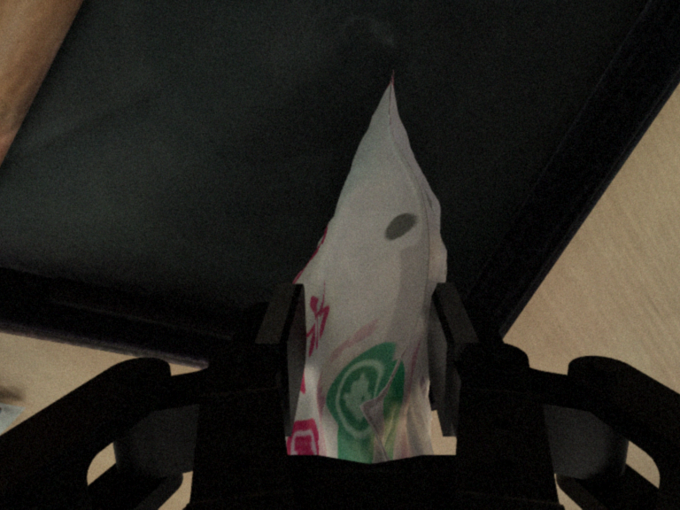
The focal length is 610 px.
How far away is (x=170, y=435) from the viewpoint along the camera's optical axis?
11.0cm

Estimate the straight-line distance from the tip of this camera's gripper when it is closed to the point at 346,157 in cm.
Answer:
12.0

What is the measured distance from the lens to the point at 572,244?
12.22 inches

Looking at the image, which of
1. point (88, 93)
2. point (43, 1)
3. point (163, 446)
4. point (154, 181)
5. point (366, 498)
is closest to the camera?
point (366, 498)

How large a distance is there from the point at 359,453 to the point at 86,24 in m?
0.183

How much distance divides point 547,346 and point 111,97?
26.1 centimetres

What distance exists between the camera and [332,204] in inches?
10.60

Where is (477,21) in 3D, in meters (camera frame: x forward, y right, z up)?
(0.236, 0.053, 0.091)

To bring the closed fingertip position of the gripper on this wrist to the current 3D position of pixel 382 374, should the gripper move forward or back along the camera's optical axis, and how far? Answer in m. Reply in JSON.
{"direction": "back", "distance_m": 0.052}

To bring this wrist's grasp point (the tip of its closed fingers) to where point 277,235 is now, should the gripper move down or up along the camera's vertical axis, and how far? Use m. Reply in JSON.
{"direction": "up", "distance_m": 0.027}

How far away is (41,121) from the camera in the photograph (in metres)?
0.230

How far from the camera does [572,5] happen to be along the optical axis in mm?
238

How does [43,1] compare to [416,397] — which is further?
[43,1]

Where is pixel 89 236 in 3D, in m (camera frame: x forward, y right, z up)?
(0.258, -0.105, 0.008)

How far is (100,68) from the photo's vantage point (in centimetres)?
22.3

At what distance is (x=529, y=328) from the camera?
1.107 ft

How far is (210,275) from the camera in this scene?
27.8 centimetres

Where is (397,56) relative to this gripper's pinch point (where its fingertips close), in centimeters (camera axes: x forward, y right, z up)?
(8.4, 1.6, 9.6)

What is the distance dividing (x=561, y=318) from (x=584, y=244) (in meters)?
0.048

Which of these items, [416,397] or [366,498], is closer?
[366,498]

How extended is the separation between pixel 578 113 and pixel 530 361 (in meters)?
0.152

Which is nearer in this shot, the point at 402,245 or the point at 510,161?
the point at 402,245

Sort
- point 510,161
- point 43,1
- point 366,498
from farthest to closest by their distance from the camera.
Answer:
point 510,161 → point 43,1 → point 366,498

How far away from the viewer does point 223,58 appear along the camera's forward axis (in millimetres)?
229

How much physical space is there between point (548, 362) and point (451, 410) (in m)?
0.251

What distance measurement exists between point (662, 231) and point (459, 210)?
0.118 m

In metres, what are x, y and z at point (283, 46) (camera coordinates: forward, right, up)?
(0.230, -0.021, 0.079)
